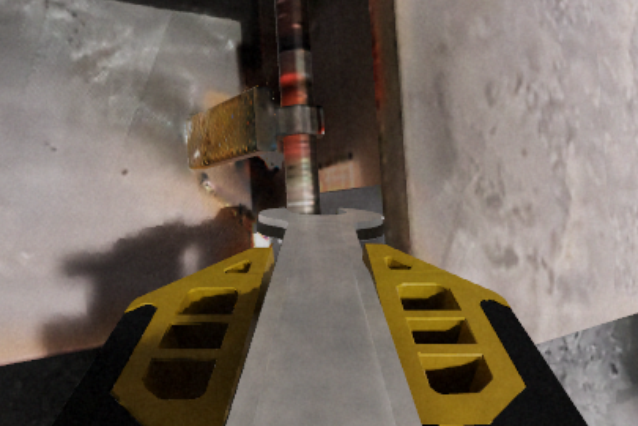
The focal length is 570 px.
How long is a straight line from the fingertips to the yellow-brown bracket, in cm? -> 13.0 cm.
